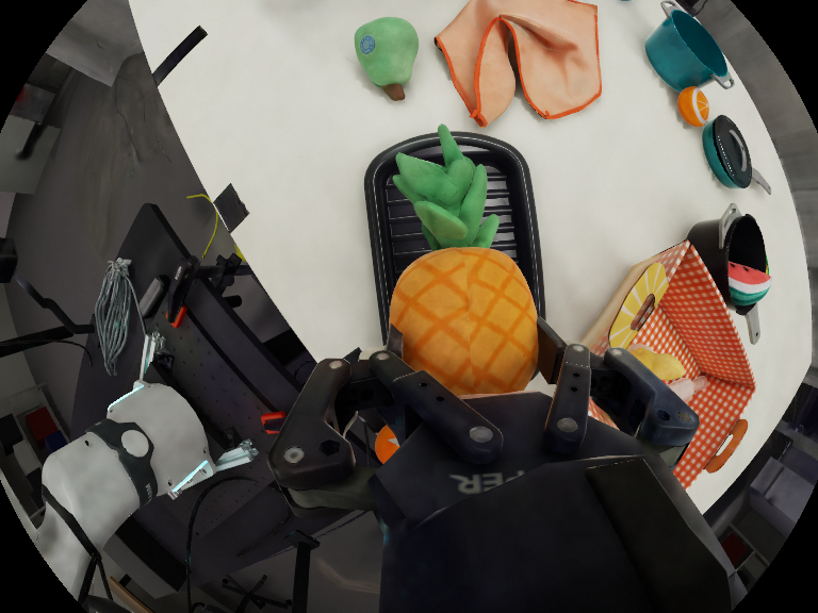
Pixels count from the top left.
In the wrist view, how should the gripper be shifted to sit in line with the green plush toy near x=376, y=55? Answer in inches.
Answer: Correction is 2.5 in left and 8.5 in up.
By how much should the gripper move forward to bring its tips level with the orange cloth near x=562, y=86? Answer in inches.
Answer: I'd say 6.4 in.
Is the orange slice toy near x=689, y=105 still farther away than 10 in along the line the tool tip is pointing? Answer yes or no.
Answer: No.
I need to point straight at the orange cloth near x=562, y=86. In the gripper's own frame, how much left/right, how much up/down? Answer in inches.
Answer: The in-plane displacement from the gripper axis to the orange cloth near x=562, y=86 amounts to 5.4 in right and 8.2 in up.
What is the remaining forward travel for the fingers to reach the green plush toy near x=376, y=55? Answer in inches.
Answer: 5.5 in.
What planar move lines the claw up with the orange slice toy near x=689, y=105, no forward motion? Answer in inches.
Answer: Needs 13.3 in right and 9.5 in up to point at the orange slice toy near x=689, y=105.
